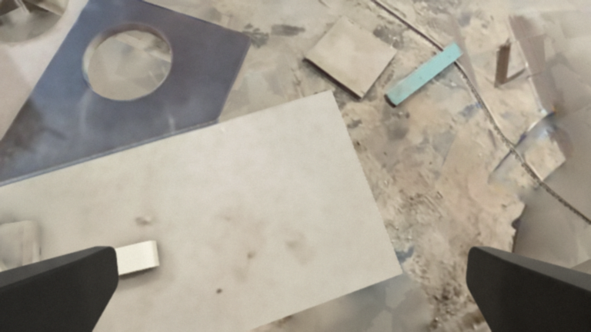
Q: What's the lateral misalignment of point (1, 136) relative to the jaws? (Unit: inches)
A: Best guess: 12.7 inches left.
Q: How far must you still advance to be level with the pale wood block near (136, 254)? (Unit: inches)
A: About 7.8 inches.
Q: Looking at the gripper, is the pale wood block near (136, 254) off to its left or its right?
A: Looks like left.
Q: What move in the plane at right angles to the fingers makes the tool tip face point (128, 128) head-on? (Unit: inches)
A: I'd say 7.1 inches left and 0.6 inches up.
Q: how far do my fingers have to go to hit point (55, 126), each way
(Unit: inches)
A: Travel 10.1 inches left, 0.7 inches up and 11.1 inches forward.
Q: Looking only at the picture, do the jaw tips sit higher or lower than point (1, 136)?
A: The jaw tips are lower in the picture.
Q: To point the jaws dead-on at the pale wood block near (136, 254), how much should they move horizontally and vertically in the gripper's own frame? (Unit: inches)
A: In the gripper's frame, pointing the fingers straight at the pale wood block near (136, 254) calls for a shift of 5.5 inches left and 3.6 inches down.
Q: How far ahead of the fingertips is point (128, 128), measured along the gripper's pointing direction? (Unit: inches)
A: I'd say 11.2 inches.
